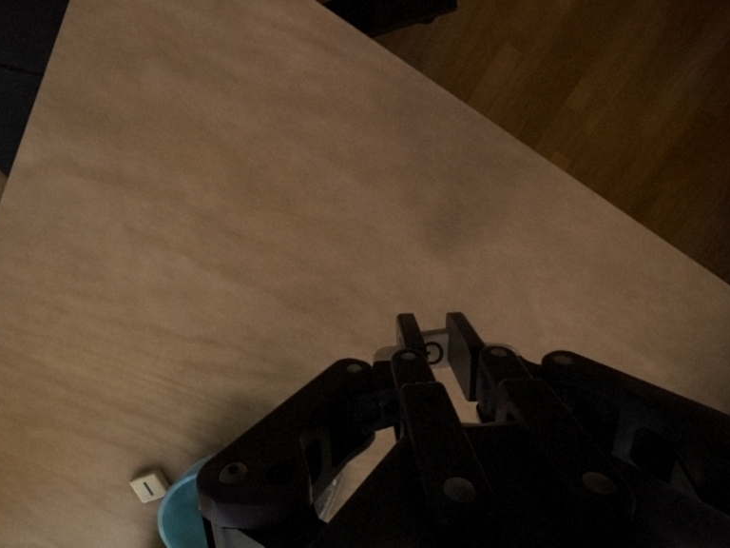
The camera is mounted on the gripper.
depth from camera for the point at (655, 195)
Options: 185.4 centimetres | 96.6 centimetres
96.6 centimetres
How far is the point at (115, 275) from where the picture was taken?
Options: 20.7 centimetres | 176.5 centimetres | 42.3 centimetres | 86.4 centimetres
20.7 centimetres
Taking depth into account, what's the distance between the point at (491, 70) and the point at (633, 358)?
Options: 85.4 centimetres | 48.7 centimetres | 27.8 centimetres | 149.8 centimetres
85.4 centimetres
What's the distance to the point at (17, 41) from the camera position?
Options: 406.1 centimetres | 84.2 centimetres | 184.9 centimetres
84.2 centimetres
